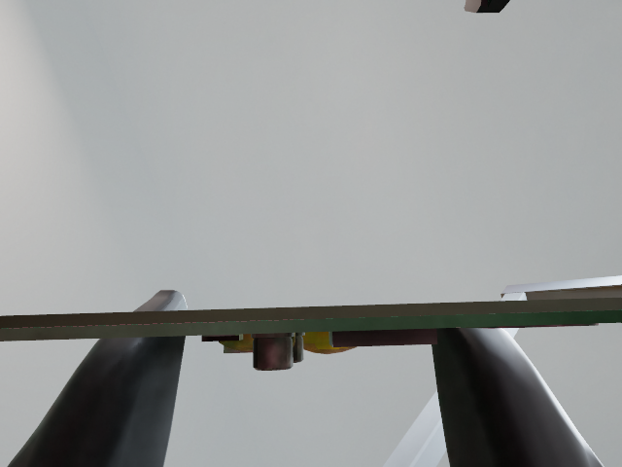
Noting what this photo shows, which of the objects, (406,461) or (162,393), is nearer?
(162,393)

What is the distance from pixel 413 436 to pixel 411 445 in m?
0.018

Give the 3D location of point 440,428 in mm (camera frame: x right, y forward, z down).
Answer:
(169, 706, 254)

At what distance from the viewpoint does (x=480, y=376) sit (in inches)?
3.01

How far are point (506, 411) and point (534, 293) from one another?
1021 millimetres

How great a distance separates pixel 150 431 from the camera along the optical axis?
0.268ft

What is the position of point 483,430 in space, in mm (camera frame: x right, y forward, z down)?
(23, 73, 26)

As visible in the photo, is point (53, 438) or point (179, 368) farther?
point (179, 368)

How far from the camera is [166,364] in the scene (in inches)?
3.53

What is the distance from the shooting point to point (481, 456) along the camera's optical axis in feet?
0.242

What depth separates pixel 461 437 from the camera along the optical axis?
83 millimetres

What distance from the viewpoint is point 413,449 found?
2.201 ft

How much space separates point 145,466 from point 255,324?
2.27 inches

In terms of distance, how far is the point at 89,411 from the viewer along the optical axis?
7.0cm

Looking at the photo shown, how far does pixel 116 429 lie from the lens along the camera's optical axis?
0.231 feet

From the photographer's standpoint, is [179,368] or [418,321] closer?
[418,321]

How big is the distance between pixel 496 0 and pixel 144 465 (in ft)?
0.278
